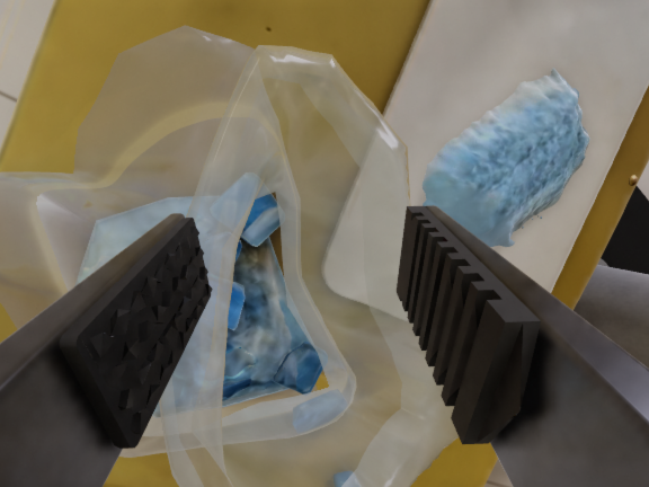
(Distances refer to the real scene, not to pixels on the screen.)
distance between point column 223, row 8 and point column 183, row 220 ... 17.3 cm.
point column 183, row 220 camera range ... 6.4 cm.
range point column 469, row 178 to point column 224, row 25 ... 18.2 cm.
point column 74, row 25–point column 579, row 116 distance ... 32.7 cm.
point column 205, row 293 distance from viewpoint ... 7.1 cm.
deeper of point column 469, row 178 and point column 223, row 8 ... Point column 469, row 178.
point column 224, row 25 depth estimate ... 17.1 cm.
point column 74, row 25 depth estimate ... 15.3 cm.
